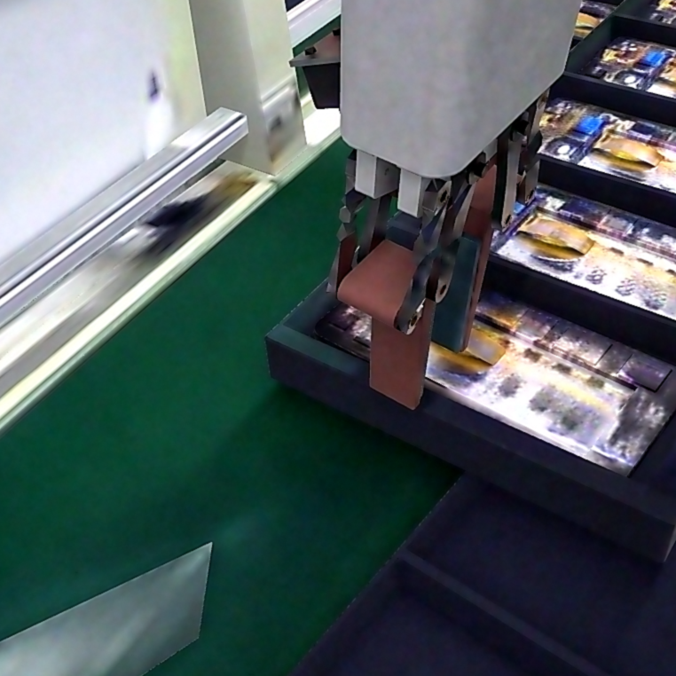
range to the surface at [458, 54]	9.2 in.
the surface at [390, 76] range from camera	9.7 in.
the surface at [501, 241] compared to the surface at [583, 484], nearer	The surface at [583, 484].
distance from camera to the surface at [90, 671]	14.3 in.
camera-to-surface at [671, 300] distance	17.6 in.
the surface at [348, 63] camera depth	10.0 in.
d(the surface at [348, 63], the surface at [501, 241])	9.7 in.
